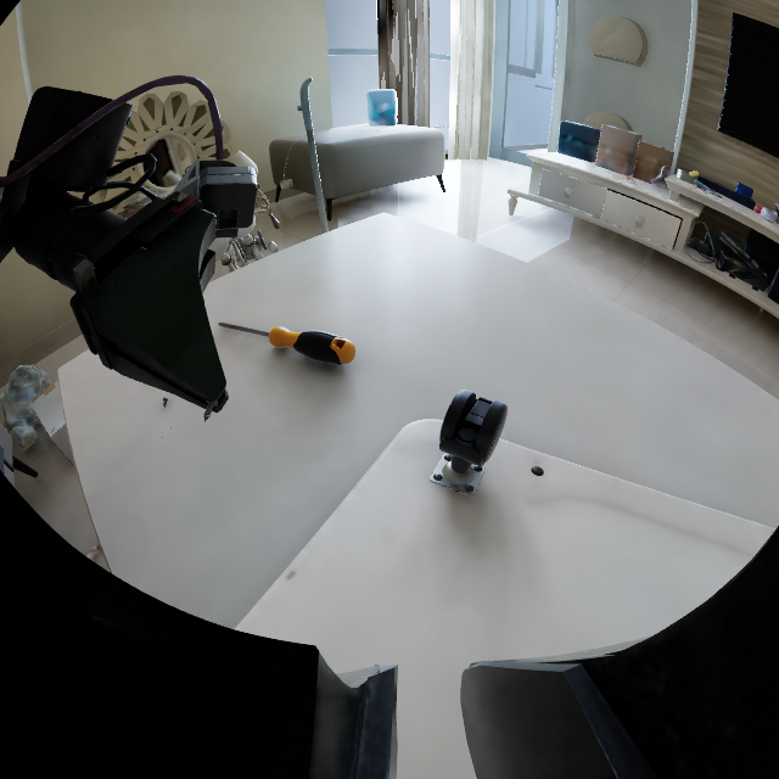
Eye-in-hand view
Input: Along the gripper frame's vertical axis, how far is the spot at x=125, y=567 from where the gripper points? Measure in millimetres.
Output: It's 94 millimetres down.
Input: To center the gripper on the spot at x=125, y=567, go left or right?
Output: Left, judging by the image.
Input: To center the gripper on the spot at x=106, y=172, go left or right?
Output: Left, judging by the image.
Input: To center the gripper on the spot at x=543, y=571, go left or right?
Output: Right, judging by the image.
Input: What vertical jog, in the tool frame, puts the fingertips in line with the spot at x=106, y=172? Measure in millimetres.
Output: Shift 197 millimetres up.
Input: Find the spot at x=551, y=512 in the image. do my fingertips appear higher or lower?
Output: In the image, the fingertips appear lower than the spot at x=551, y=512.
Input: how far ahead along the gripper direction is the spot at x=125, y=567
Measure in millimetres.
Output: Something like 172 millimetres.
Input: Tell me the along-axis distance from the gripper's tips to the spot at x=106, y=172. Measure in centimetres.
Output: 11.5 centimetres forward.
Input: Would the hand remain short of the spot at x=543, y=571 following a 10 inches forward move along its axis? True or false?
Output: False.
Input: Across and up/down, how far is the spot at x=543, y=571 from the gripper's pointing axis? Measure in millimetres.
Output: Shift 82 millimetres right and 52 millimetres down.
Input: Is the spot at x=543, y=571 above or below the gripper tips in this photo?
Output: The spot at x=543, y=571 appears above the gripper tips in the photo.
